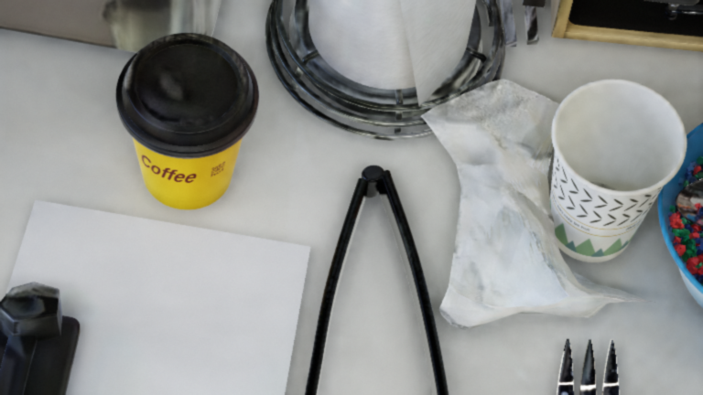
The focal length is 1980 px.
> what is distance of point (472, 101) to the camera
138 cm
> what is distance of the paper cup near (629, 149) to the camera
133 cm
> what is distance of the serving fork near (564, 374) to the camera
129 cm
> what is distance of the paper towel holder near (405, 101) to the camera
138 cm
